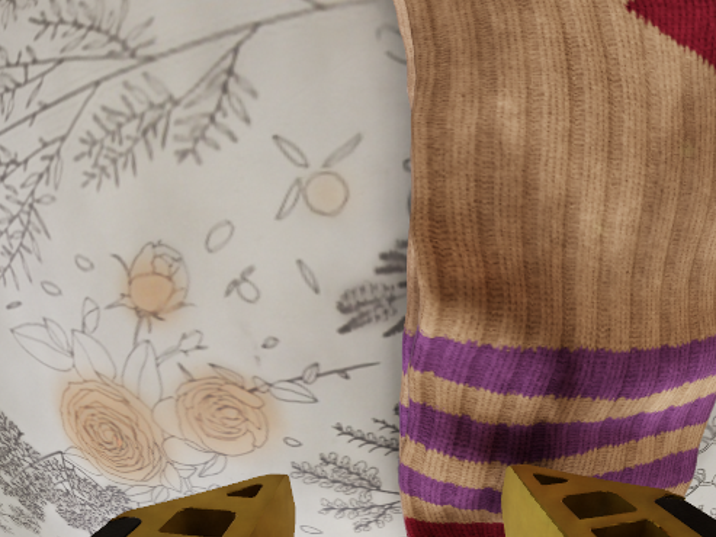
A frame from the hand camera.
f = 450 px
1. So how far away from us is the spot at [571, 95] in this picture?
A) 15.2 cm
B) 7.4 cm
B) 7.4 cm
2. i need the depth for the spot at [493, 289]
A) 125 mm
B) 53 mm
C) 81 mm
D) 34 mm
C) 81 mm
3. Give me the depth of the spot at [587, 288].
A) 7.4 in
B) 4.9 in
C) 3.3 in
C) 3.3 in
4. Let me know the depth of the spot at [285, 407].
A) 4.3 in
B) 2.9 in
A) 4.3 in
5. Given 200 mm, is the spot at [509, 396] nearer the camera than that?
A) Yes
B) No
A) Yes
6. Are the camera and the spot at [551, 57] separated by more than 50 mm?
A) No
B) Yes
B) Yes
